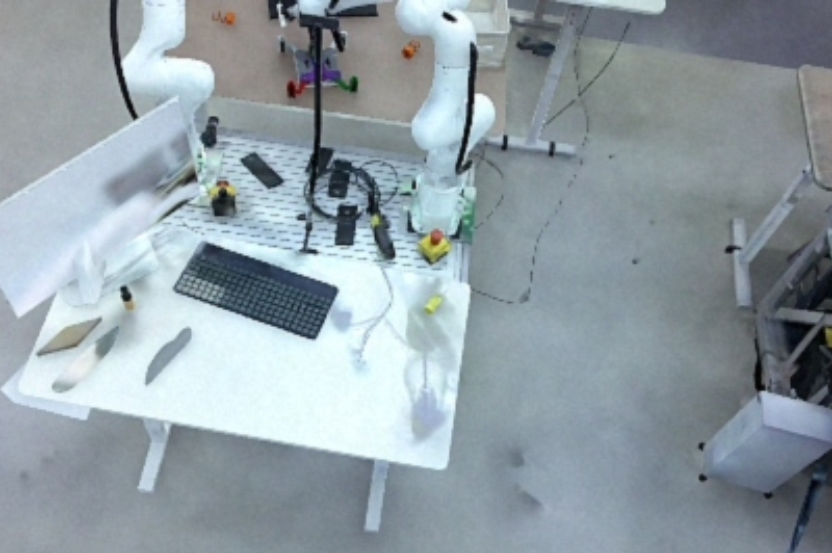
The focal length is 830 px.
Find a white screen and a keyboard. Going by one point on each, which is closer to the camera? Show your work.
White screen: pixel (100, 196), depth ~ 208.7 cm
Keyboard: pixel (294, 292), depth ~ 236.4 cm
Compare the depths: 208.7 < 236.4
Closer: white screen
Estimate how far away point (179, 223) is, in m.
2.553
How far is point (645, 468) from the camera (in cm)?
316.4
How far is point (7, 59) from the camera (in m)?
3.807
